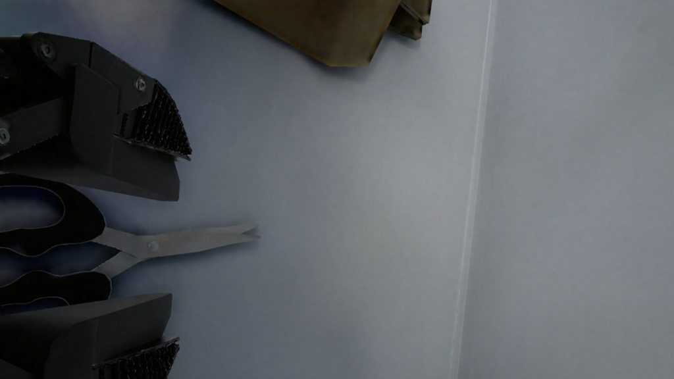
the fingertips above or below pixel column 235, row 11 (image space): Below.
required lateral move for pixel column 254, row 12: Right.
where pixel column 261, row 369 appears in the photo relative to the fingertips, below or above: Below.
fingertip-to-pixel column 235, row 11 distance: 139 mm.
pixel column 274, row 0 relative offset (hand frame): Right 34 mm, then up 142 mm, then forward 46 mm.
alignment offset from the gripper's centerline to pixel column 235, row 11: Right 13 mm, then up 133 mm.
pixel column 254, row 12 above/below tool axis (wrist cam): Up 135 mm.
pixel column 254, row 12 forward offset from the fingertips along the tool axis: 45 mm.
